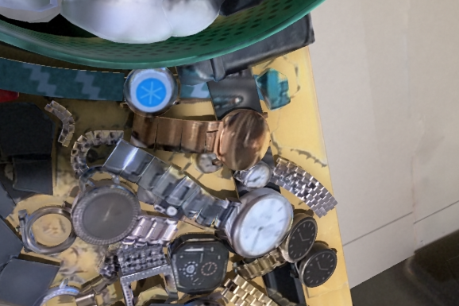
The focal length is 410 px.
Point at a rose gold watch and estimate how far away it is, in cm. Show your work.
Position in the image: (249, 143)
Edges: (133, 123), (271, 144)
Apparent size = √((271 − 133)² + (144 − 123)²) = 140 px
Actual size ≈ 8.4 cm
Distance = focal length × actual size / apparent size = 410 × 8.4 / 140 = 24.6 cm
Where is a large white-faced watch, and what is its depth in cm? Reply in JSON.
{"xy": [269, 211], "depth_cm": 26.5}
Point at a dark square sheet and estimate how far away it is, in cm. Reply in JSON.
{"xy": [9, 284], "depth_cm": 25.5}
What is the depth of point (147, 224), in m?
0.26
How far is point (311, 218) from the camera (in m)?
0.29
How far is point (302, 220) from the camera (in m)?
0.28
